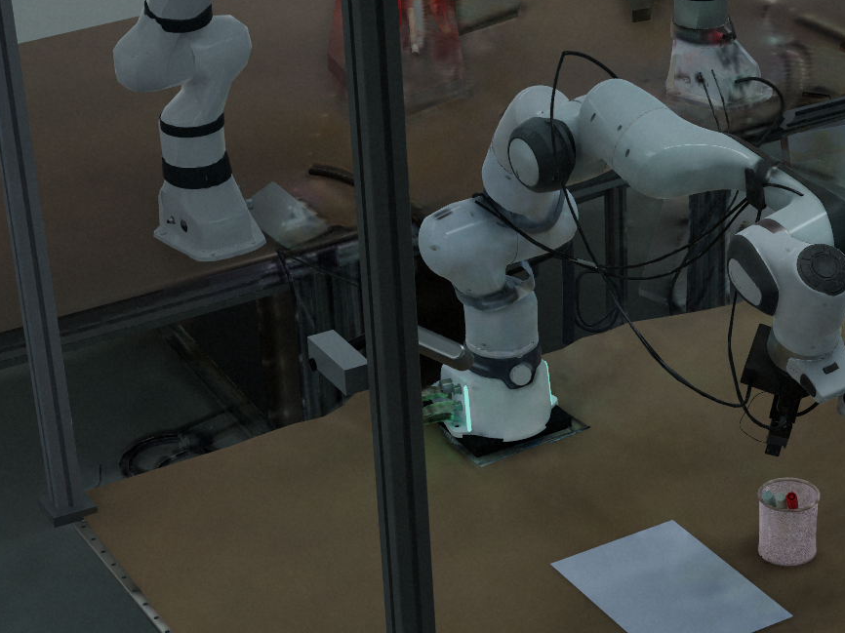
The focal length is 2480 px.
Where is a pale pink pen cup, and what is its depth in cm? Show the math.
Pixel: (805, 550)
Edges: (788, 478), (788, 566)
Size in pixels = 566 - 478 = 88 px
True size ≈ 12.7 cm
Depth = focal length × true size / size in pixels = 2480 × 12.7 / 88 = 357.9 cm
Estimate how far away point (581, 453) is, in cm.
382.7
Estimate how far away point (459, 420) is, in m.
3.873
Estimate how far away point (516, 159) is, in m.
3.379
